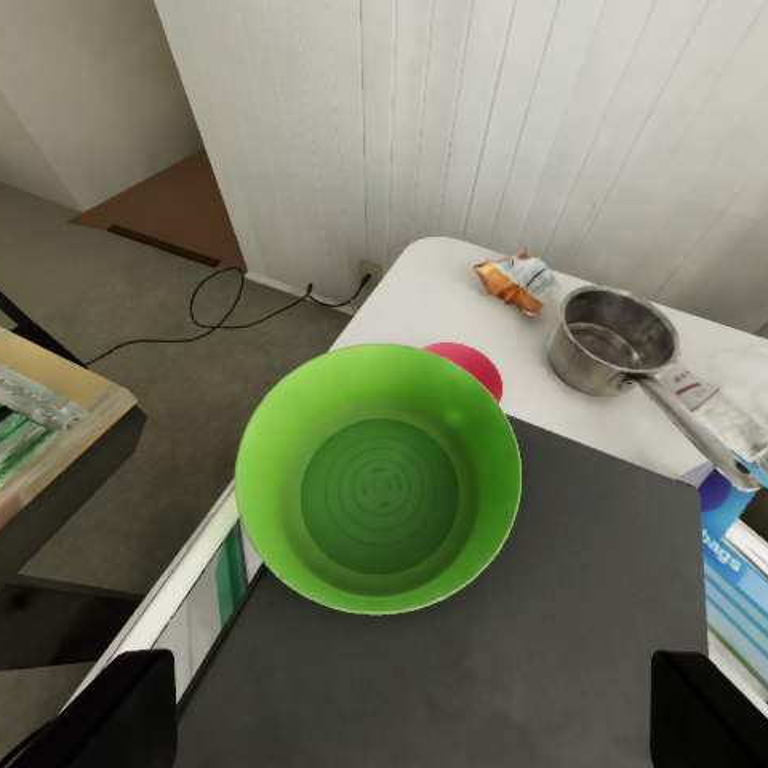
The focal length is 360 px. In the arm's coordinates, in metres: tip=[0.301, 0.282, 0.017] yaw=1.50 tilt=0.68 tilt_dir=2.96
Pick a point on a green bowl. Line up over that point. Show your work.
Green bowl: pixel (426, 480)
Spot straight below the gripper: (391, 644)
Error right in the image: about 0.016 m
Error up in the image: about 0.072 m
Image right, in the arm's axes = (cos(yaw), sin(yaw)) = (cos(1.50), sin(1.50)) = (0.071, 0.997)
Image up, in the arm's axes = (-sin(yaw), cos(yaw)) = (-0.997, 0.071)
Move = error right * image right + error up * image up = 0.016 * (0.071, 0.997) + 0.072 * (-0.997, 0.071) = (-0.071, 0.021) m
Goal = tip + move = (0.301, 0.282) + (-0.071, 0.021) = (0.230, 0.303) m
Length of the move = sqrt((-0.071)^2 + 0.021^2) = 0.074 m
Lined up before moving (within 0.02 m)? 0.074 >= 0.02, so no
